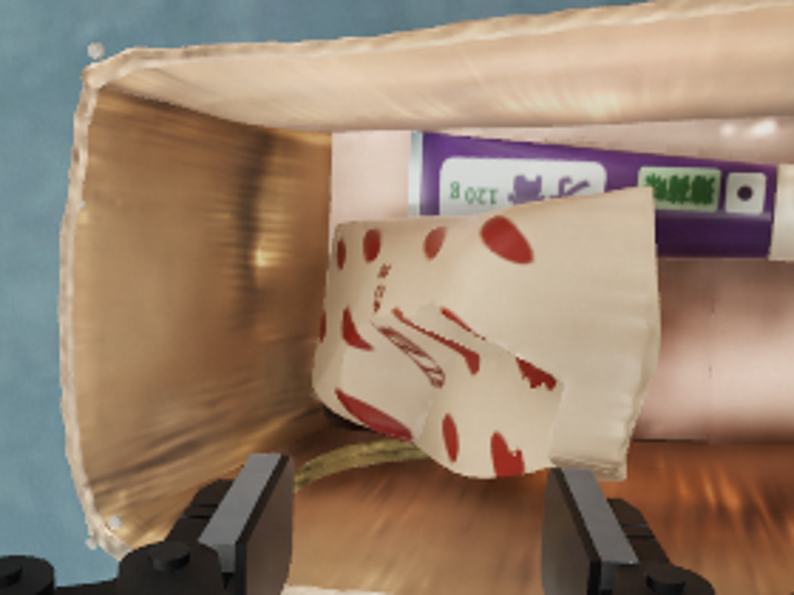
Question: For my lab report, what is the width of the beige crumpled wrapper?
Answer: 7.5 centimeters.

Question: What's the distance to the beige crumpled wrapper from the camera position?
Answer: 25.5 centimeters.

